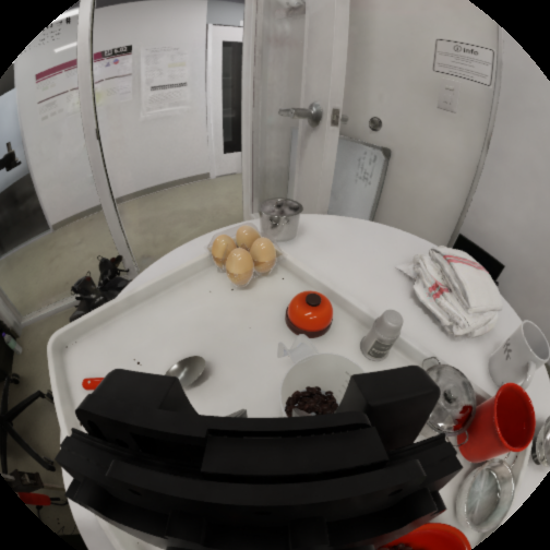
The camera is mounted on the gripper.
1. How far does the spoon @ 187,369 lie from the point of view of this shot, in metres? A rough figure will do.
0.26 m or so.
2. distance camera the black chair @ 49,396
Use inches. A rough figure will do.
The depth is 26 in.
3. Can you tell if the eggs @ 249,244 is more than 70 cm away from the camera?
No
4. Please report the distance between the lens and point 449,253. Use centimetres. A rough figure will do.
About 36 cm from the camera.
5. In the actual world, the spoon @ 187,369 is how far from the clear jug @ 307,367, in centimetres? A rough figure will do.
It's about 15 cm.
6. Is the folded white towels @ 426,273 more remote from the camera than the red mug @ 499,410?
Yes
